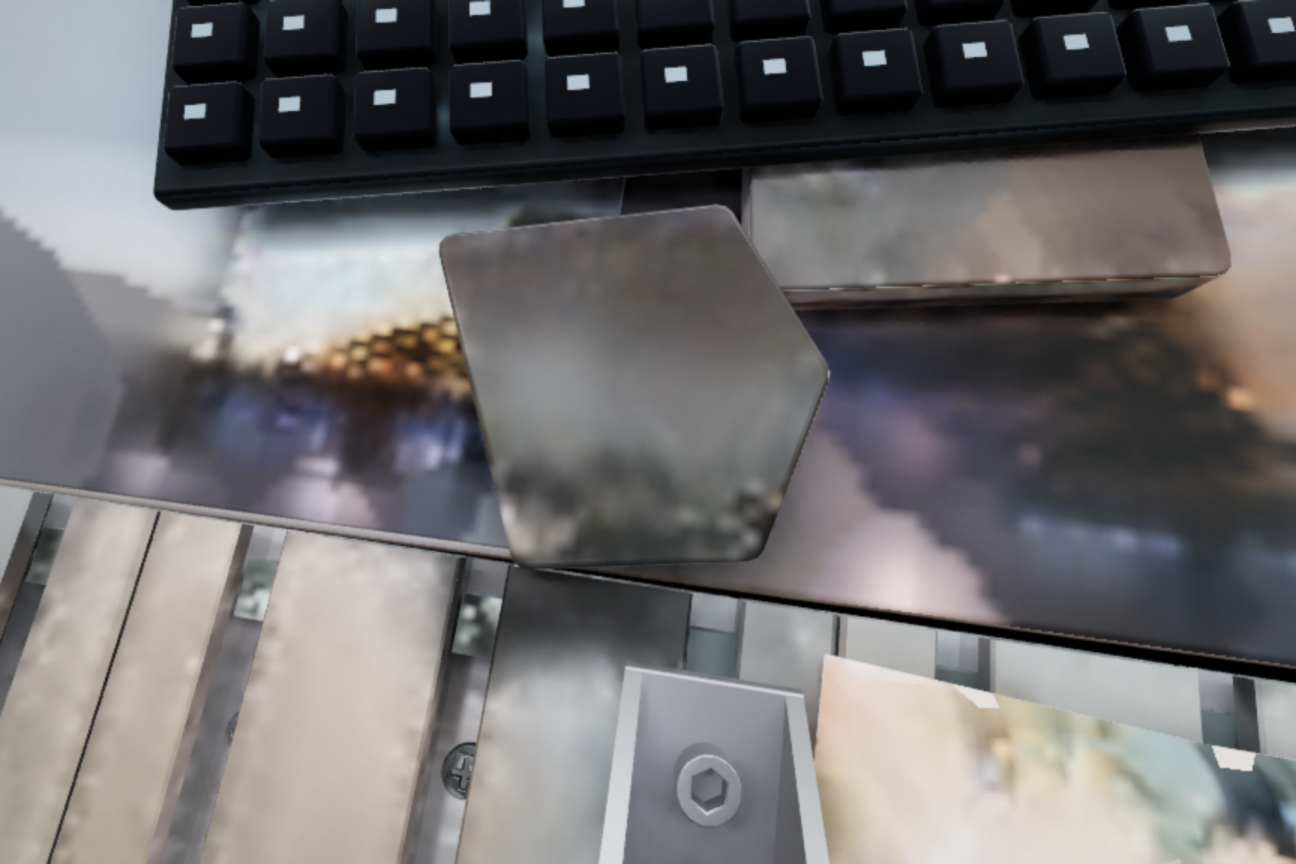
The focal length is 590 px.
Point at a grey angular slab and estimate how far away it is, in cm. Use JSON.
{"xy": [639, 359], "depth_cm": 10.0}
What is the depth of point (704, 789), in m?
0.087
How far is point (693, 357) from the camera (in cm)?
9.9
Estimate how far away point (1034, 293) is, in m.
0.116
